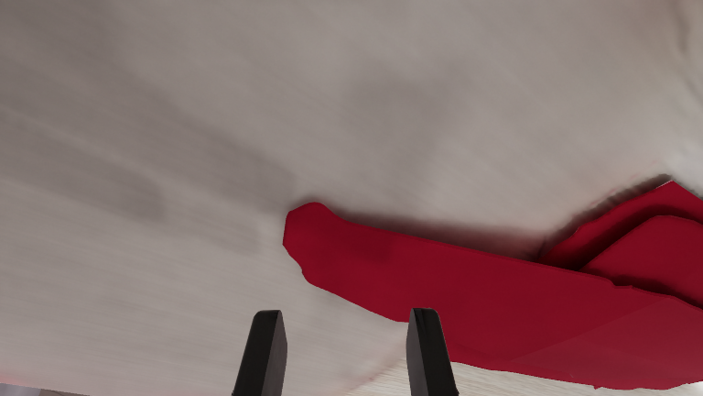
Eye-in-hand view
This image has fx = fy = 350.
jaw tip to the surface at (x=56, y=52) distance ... 4 in
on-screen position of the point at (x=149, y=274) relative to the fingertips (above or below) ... above
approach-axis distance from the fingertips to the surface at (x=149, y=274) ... 1 in
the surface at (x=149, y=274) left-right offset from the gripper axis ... 3 in to the left
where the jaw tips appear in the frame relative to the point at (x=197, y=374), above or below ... above
